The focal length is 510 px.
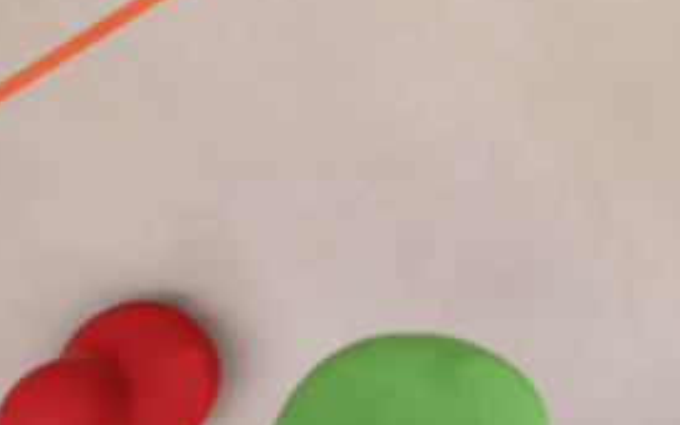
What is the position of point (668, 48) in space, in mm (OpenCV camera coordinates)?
(113, -57, 161)

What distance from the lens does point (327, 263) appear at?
16.5 cm

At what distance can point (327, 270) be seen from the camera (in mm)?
165

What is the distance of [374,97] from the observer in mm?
166

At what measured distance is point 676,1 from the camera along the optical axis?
162mm

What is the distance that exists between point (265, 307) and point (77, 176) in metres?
0.073

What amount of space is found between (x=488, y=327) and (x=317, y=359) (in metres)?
0.054

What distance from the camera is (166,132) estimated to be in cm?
16.9

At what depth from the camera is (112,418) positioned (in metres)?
0.135

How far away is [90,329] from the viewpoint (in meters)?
0.153

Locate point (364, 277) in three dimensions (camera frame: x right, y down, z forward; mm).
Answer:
(9, 19, 165)

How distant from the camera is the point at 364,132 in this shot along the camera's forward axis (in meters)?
0.166
